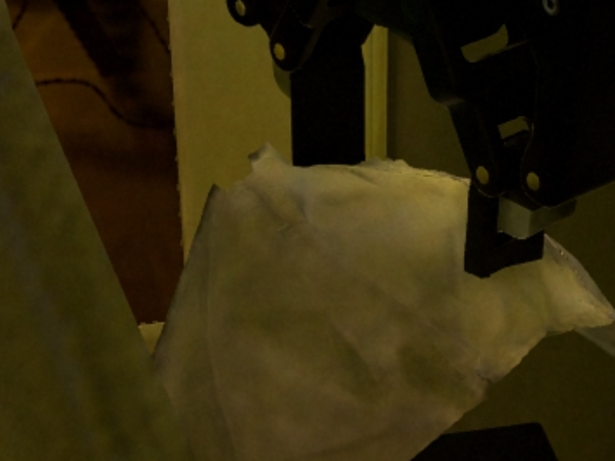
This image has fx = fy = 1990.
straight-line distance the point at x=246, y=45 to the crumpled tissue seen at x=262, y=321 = 41.1 inches.
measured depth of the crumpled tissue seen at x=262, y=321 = 20.7 inches.
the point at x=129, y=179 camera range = 63.1 inches.
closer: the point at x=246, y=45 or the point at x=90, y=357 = The point at x=90, y=357.
